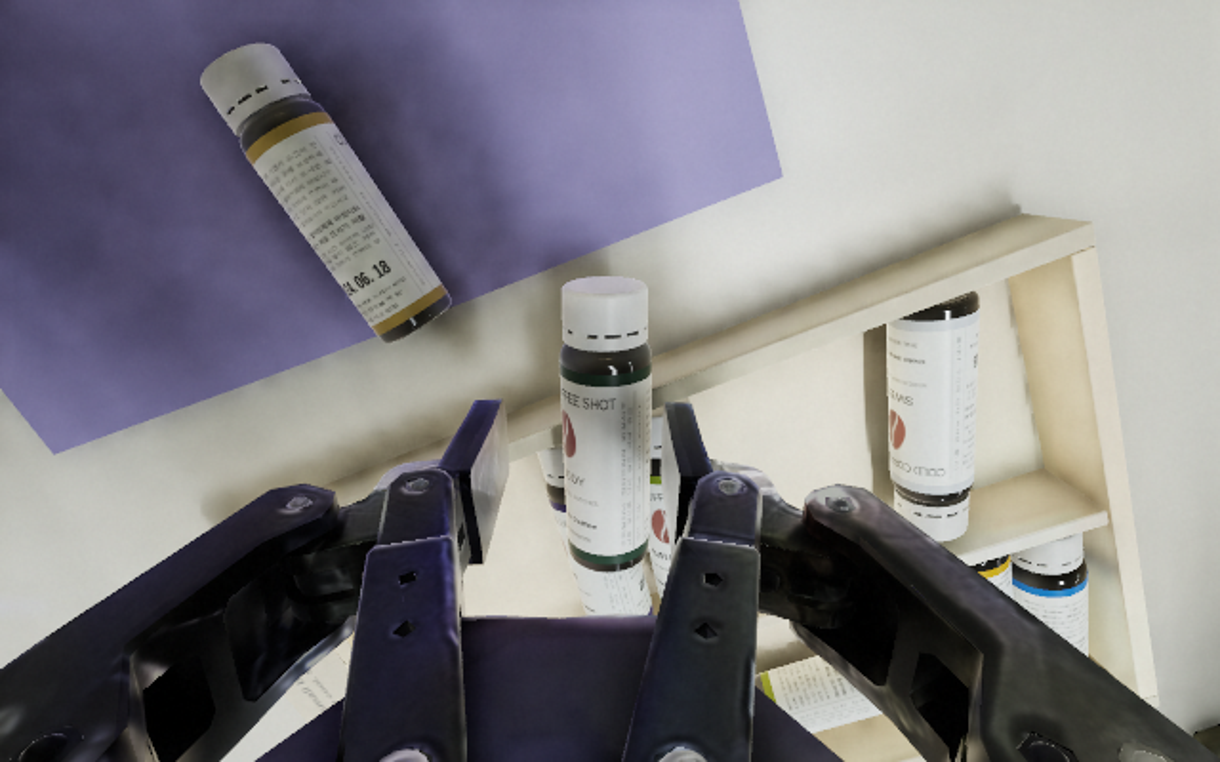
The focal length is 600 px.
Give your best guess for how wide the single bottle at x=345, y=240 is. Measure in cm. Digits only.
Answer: 2.3
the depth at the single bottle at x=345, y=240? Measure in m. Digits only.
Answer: 0.157
